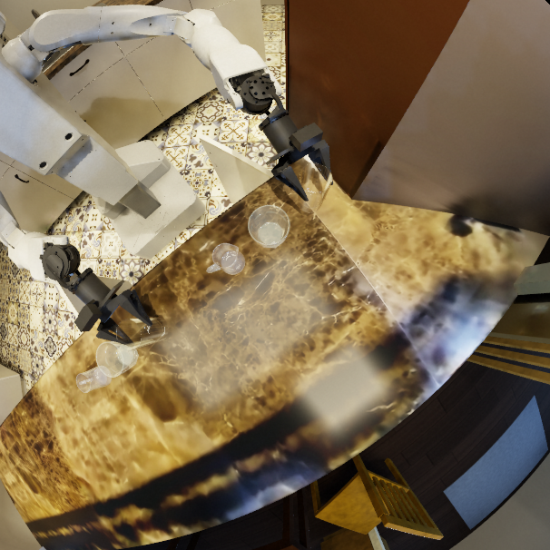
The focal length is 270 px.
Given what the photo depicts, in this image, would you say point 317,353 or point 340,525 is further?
point 340,525

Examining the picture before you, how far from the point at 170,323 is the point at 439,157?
2.044 ft

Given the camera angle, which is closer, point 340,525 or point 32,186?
point 340,525

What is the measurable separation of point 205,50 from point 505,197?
726 mm

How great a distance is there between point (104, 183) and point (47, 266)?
0.701 m

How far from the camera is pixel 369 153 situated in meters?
0.403

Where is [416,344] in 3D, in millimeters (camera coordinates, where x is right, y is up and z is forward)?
(323, -157, 544)

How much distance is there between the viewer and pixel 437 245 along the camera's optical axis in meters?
0.565

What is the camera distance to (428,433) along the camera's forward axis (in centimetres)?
141.2

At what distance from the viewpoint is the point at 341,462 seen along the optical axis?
1.705 ft

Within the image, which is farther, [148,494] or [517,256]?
[517,256]

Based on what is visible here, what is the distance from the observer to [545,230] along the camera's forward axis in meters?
0.518

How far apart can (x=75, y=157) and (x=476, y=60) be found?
1.051 metres

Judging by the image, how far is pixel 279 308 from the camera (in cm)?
56.3

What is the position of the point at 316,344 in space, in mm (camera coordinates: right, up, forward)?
(88, -147, 553)

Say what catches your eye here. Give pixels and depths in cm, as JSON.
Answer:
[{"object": "clear glass tumbler", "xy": [260, 221], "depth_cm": 55.2}, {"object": "clear glass container", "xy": [99, 379], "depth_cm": 50.6}]

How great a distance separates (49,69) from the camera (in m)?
0.712

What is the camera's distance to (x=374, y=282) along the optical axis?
1.842ft
